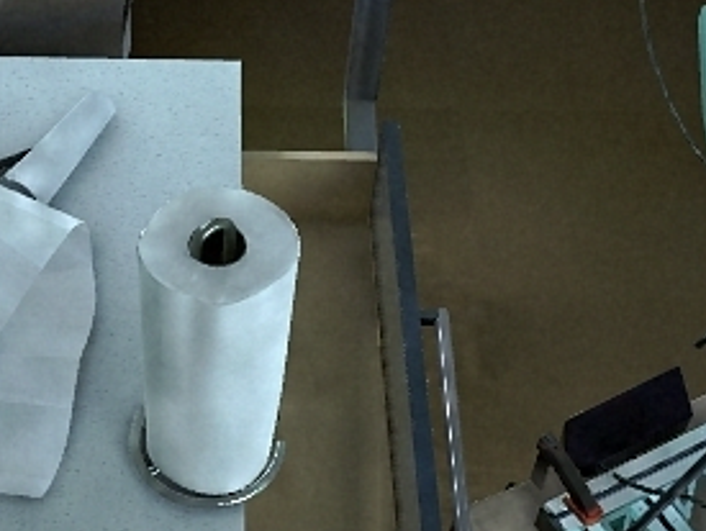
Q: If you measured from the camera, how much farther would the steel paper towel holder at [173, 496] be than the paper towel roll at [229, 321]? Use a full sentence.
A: Seen from the camera, the steel paper towel holder at [173, 496] lies further off than the paper towel roll at [229, 321] by about 0.20 metres.
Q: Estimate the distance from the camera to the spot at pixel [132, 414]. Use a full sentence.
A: The distance between the lens and the spot at pixel [132, 414] is 1.37 metres.
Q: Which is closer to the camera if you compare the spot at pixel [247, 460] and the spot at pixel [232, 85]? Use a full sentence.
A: Comparing the spot at pixel [247, 460] and the spot at pixel [232, 85], the smaller distance from the camera belongs to the spot at pixel [247, 460].
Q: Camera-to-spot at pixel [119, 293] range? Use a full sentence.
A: The camera sees the spot at pixel [119, 293] at a depth of 1.45 metres.
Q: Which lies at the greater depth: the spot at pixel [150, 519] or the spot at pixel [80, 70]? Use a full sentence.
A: Of the spot at pixel [150, 519] and the spot at pixel [80, 70], the more remote from the camera is the spot at pixel [80, 70].
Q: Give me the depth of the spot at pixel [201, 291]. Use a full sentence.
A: Measured from the camera, the spot at pixel [201, 291] is 1.11 metres away.
